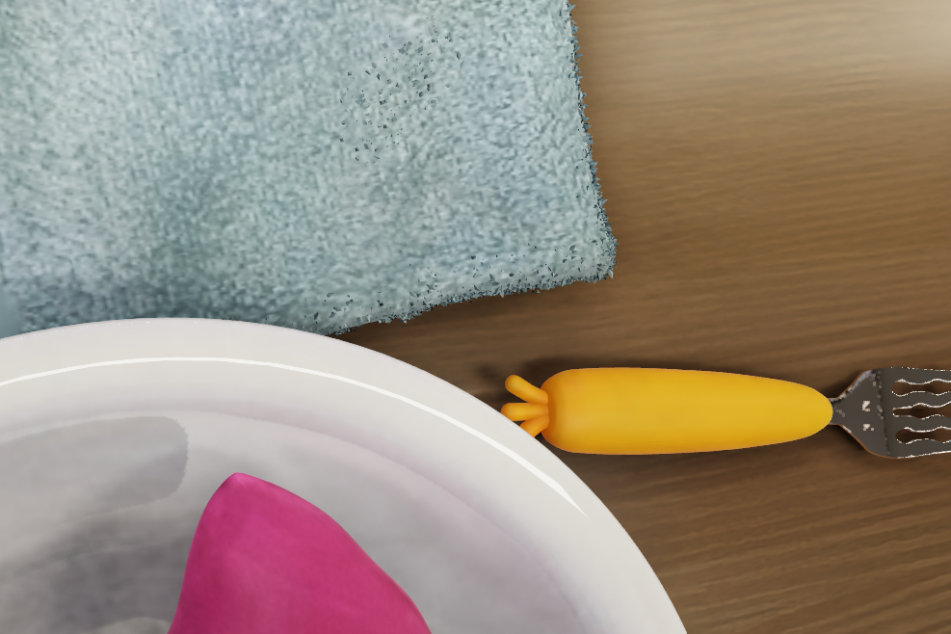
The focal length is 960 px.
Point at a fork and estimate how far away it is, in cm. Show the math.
Pixel: (714, 412)
Edges: (730, 373), (730, 449)
Size in the image = 449 − 373 = 76 px
Real size ≈ 2.0 cm
Depth = focal length × real size / size in the image = 960 × 2.0 / 76 = 25.3 cm
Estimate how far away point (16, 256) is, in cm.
18.4
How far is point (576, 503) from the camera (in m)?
0.172
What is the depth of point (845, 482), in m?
0.277
